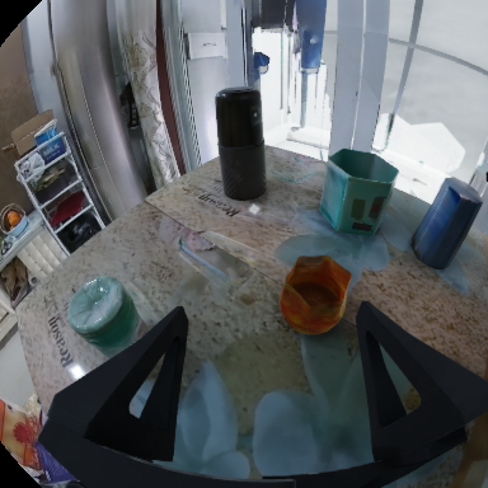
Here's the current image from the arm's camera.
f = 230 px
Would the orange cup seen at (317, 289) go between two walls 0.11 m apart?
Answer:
Yes.
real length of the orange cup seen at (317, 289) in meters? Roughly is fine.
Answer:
0.08 m.
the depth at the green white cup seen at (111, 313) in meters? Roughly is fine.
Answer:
0.15 m.
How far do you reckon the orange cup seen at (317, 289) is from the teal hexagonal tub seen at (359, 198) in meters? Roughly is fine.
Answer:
0.13 m.
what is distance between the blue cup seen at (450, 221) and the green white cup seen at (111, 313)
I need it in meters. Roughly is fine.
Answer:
0.37 m.
